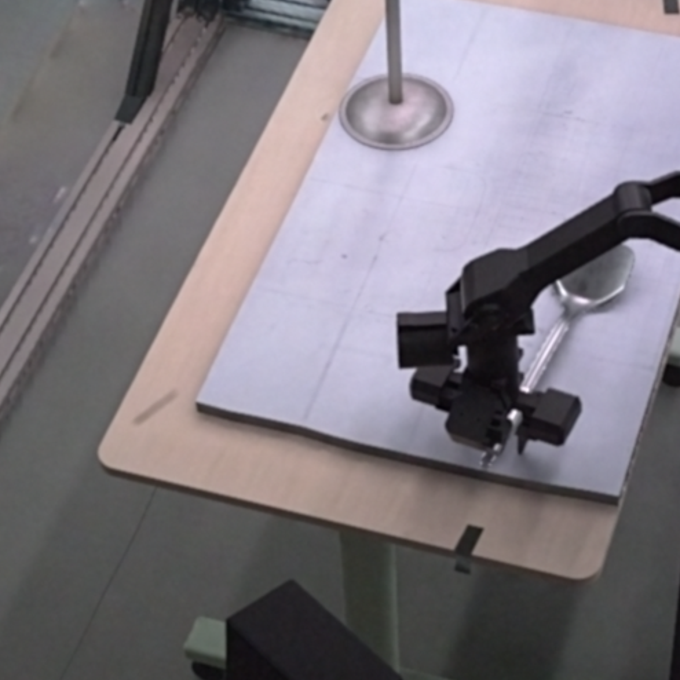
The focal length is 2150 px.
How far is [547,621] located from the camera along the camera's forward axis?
10.075ft

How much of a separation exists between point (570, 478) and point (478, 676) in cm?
68.6

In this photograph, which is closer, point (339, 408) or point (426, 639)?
point (339, 408)

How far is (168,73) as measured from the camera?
3834mm

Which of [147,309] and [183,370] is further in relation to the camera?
[147,309]

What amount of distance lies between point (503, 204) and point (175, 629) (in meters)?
0.827

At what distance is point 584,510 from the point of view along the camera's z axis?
7.885ft

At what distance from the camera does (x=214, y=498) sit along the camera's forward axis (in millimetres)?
2456

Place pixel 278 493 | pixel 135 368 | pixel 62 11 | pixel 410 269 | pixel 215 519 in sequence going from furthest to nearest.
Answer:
pixel 62 11 → pixel 135 368 → pixel 215 519 → pixel 410 269 → pixel 278 493

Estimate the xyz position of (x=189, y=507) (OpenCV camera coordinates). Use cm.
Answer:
(-22.7, 25.1, 323.4)

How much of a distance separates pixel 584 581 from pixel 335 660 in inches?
33.92

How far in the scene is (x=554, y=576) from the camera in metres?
2.350

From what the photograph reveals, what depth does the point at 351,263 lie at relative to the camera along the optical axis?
2.650m

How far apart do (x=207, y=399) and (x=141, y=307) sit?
101.9 centimetres

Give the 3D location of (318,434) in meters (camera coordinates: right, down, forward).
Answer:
(-0.025, 0.109, 2.478)

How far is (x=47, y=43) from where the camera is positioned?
3.967 meters

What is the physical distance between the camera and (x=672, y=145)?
108.78 inches
